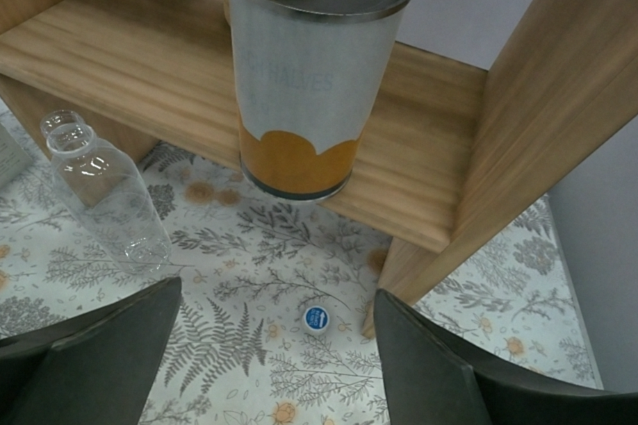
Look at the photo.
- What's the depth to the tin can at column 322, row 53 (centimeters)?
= 12.4
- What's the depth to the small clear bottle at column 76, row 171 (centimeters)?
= 24.9
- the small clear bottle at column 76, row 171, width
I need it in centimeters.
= 6.5
